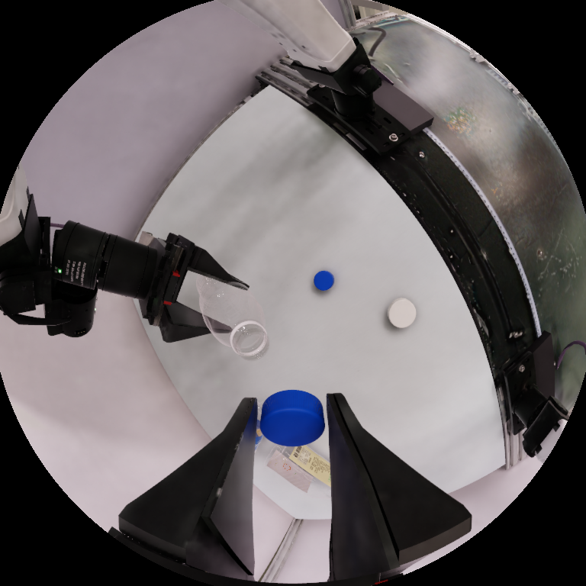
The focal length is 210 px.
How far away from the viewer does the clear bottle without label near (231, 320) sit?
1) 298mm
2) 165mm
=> 2) 165mm
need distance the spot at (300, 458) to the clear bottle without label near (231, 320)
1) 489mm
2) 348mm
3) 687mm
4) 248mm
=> 2) 348mm
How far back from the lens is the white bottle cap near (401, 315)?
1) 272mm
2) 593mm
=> 1) 272mm
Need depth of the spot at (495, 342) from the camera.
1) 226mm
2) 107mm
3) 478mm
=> 1) 226mm
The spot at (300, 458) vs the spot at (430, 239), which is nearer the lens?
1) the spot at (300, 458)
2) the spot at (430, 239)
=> 2) the spot at (430, 239)
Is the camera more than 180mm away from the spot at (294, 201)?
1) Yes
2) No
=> 1) Yes
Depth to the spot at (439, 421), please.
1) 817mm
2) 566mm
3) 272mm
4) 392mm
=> 3) 272mm
